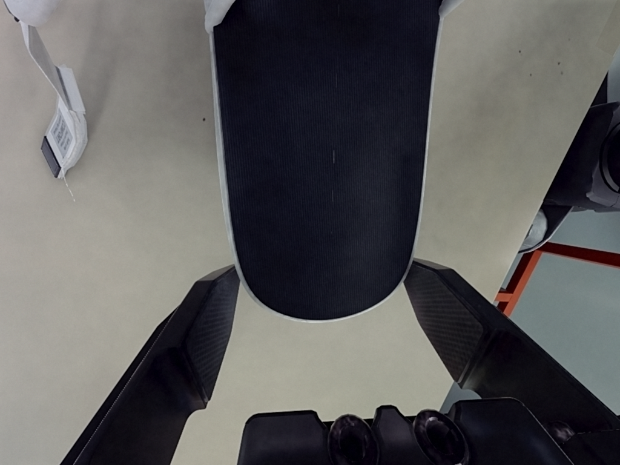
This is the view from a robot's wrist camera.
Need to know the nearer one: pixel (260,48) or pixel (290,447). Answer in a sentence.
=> Pixel (290,447) is closest.
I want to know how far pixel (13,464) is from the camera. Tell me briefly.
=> Around 19.6 centimetres.
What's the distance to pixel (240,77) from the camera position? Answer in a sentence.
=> It's roughly 7.3 centimetres from the lens.
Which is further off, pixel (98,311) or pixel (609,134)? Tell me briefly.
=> Farther: pixel (609,134)
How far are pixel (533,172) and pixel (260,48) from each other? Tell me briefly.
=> Just about 25.1 centimetres.
